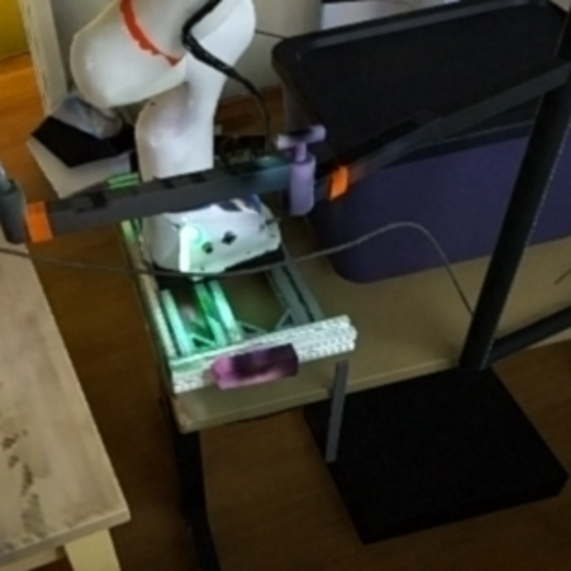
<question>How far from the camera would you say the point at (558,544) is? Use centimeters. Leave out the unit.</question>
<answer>174</answer>
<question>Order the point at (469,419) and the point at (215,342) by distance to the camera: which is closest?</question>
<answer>point at (215,342)</answer>
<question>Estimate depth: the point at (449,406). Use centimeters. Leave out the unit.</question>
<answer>191</answer>
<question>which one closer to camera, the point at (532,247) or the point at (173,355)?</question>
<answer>point at (173,355)</answer>
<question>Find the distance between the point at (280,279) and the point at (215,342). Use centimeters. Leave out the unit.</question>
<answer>16</answer>
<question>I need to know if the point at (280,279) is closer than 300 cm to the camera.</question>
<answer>yes</answer>
